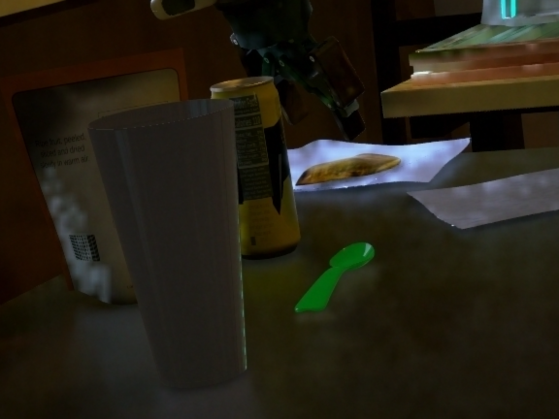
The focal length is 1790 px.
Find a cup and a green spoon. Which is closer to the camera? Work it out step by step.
Cup: at (191, 315), depth ~ 113.0 cm
Green spoon: at (310, 301), depth ~ 130.1 cm
Depths: 113.0 < 130.1
Closer: cup
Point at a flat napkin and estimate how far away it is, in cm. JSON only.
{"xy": [498, 197], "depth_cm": 155.8}
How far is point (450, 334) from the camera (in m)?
1.180
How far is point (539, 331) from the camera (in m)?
1.156
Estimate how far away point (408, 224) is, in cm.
152.6
